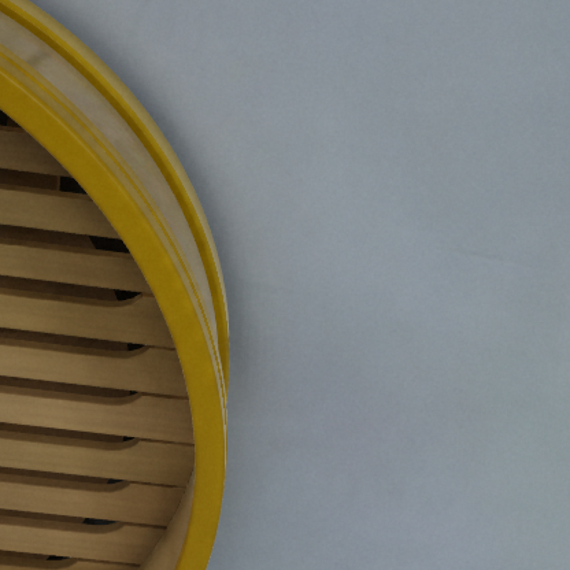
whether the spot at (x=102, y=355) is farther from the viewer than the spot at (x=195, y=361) Yes.
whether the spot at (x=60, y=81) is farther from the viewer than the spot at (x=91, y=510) No.
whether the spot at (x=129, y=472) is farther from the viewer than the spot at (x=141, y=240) Yes.
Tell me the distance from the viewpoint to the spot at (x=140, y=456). Approximately 24.9 centimetres.
